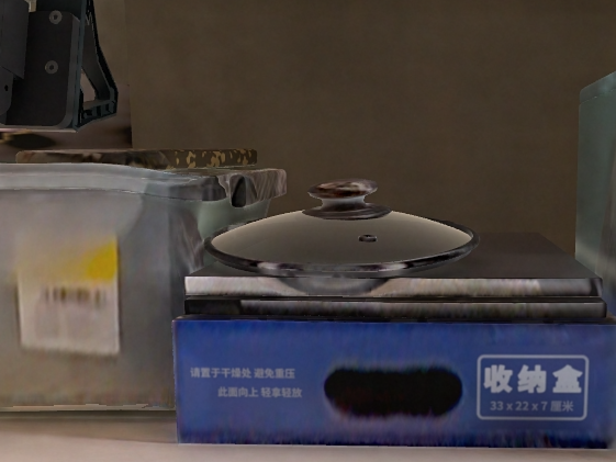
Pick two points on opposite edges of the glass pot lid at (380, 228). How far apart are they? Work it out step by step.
True size ≈ 15.1 cm
Edge pixels: (219, 228), (472, 228)
Apparent size = 472 - 219 = 253 px
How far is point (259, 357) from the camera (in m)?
0.437
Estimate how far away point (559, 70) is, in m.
0.788
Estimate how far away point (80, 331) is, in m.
0.474
